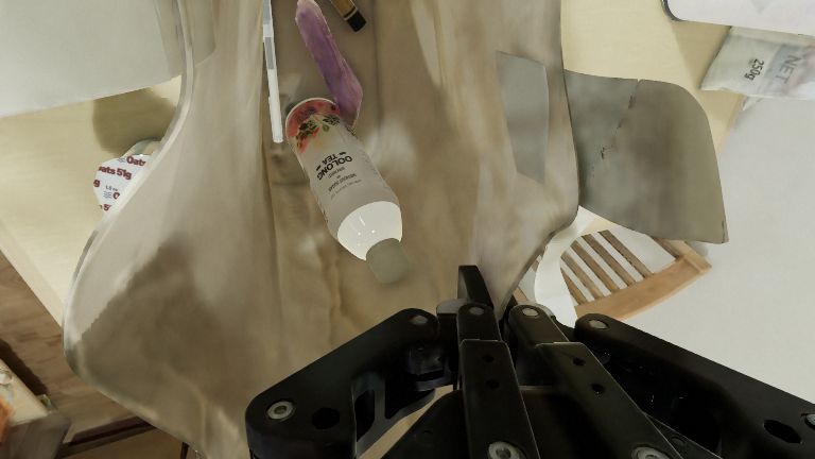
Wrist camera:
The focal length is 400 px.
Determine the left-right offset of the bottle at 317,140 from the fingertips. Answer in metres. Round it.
left: 0.12
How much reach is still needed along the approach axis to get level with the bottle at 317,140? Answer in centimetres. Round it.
22
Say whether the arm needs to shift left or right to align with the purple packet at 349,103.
left
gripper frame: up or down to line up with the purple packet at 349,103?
up
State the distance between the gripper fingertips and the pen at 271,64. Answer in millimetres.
328
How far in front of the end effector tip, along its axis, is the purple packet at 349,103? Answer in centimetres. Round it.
25
